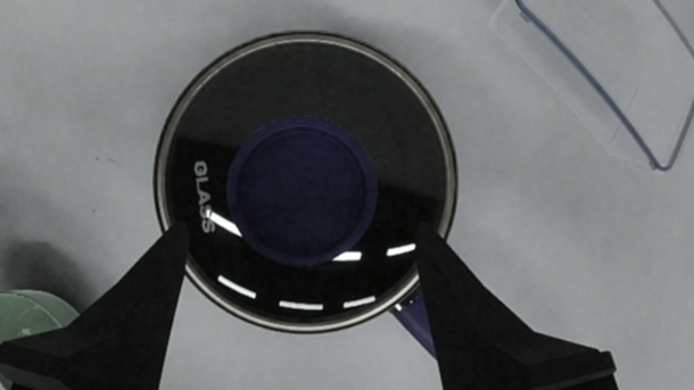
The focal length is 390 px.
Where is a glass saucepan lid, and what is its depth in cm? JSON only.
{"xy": [314, 148], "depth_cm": 15.9}
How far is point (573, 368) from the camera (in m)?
0.068
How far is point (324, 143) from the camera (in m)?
0.159
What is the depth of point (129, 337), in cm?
9.9
